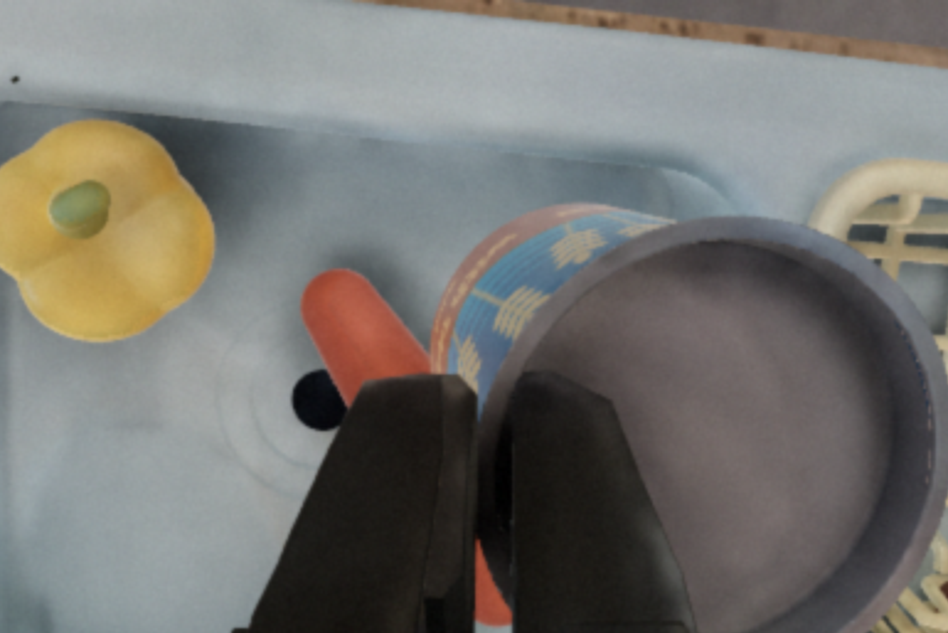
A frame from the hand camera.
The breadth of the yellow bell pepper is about 4 cm.
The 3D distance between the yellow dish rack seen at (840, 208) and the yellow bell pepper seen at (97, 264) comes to 17 cm.
